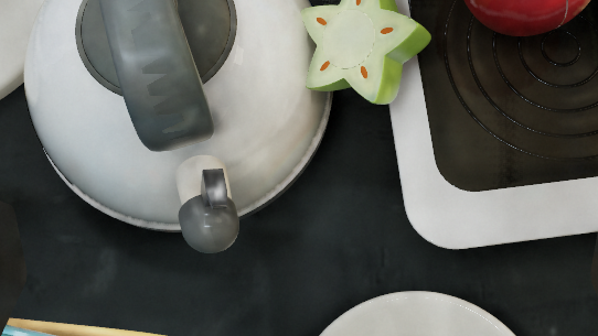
(1) dist the spot at pixel [67, 104] to the toy kettle near [181, 160]?
Solution: 4.5 centimetres
(2) How far back from the lens is the toy kettle near [181, 160]?
Solution: 31.5 centimetres
(3) Could you estimate how far the spot at pixel [255, 80] is from the camera?
Solution: 31.4 centimetres
(4) Kindly provide the distance between the spot at pixel [135, 121] and the spot at pixel [222, 231].
Solution: 5.2 centimetres
(5) Please determine whether the spot at pixel [15, 90] is closer to the camera than the spot at pixel [135, 121]. Answer yes or no.
Solution: no
(6) How far is the spot at pixel [131, 302] from where the picture was taken?
Solution: 35.9 centimetres
(7) From where this photo was taken, how far away is the spot at pixel [121, 106]?
Solution: 30.8 centimetres
